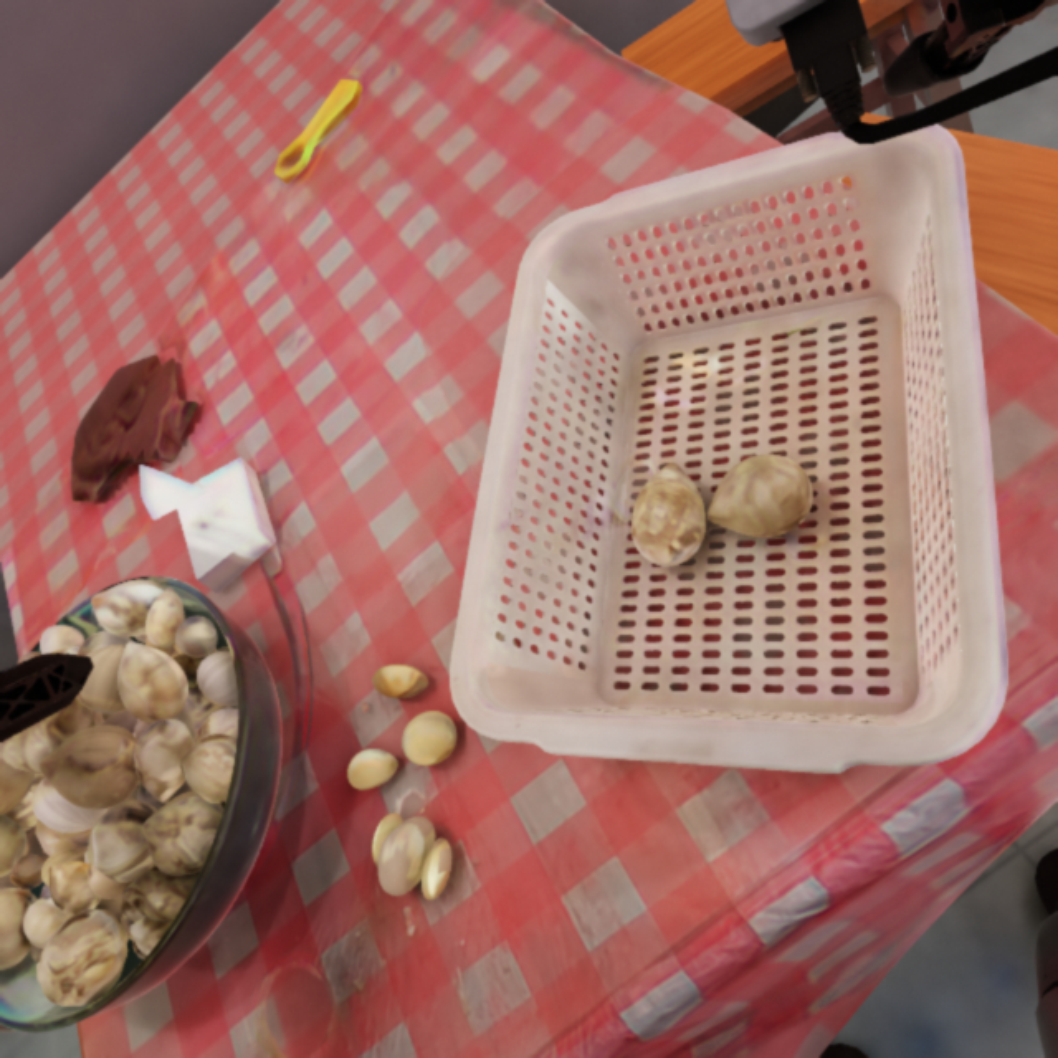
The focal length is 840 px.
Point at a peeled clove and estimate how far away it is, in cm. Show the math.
Position in the image: (369, 769)
Edge pixels: (348, 779), (393, 757)
Span in pixels = sqrt((393 - 348)**2 + (779 - 757)**2) = 50 px
Physical span ~ 3.1 cm
Depth = focal length * physical span / span in pixels = 840 * 3.1 / 50 = 52.1 cm
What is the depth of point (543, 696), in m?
0.42
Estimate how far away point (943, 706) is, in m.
0.31
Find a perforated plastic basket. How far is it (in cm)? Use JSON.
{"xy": [564, 266], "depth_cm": 50.0}
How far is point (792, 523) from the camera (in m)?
0.42
